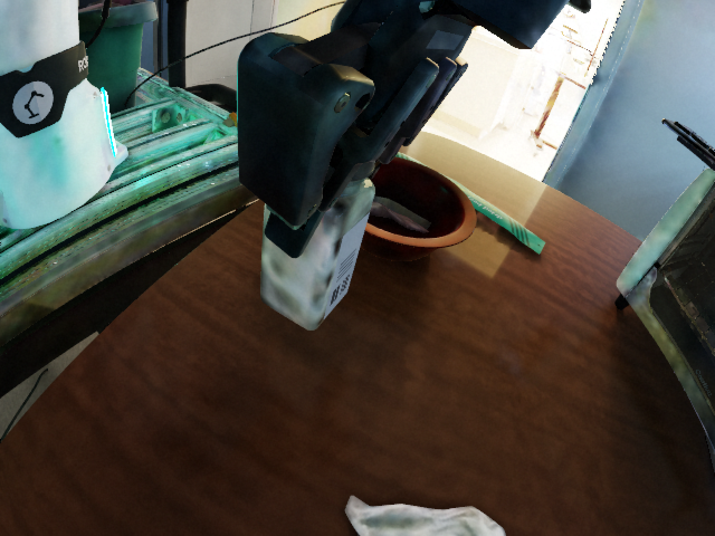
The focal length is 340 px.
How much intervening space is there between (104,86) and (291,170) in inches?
19.40

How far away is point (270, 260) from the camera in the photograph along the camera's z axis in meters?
0.18

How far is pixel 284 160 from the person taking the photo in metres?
0.08

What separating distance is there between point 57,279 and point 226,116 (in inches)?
11.72

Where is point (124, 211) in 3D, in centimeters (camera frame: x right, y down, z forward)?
(-22.8, -5.5, 28.0)

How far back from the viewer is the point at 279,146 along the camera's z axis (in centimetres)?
8.1

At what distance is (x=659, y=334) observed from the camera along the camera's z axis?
26.3cm

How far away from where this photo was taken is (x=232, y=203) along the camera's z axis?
37.6cm

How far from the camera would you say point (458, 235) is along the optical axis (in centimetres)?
27.9

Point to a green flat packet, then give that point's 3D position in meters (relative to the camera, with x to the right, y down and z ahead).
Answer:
(526, 238), at (0.201, -0.035, 0.372)

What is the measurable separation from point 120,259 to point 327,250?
0.834ft

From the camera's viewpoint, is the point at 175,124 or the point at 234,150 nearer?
the point at 234,150

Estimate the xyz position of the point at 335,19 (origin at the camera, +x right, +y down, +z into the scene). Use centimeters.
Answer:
(-0.6, -6.7, 7.6)

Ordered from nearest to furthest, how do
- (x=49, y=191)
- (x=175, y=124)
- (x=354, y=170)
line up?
(x=354, y=170) → (x=49, y=191) → (x=175, y=124)

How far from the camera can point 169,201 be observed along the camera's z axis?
1.034 ft

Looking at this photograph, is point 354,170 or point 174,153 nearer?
point 354,170

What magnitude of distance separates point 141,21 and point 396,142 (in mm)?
431

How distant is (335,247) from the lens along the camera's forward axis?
156 mm
